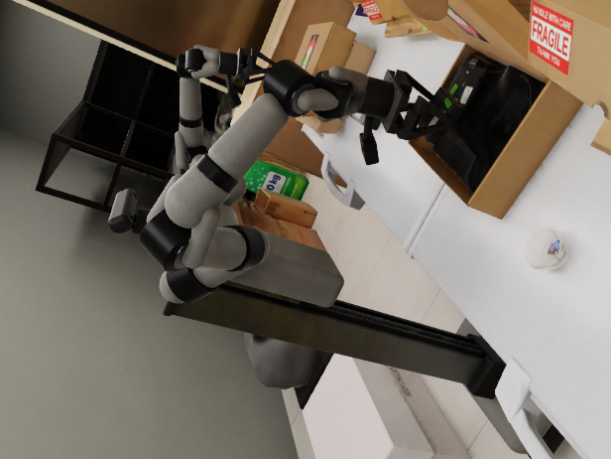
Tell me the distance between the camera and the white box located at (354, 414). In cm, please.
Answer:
~191 centimetres
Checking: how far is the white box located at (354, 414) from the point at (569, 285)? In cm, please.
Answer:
~144 centimetres
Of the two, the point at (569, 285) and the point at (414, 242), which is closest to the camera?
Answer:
the point at (569, 285)
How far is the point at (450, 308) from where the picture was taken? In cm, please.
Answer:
~216 centimetres
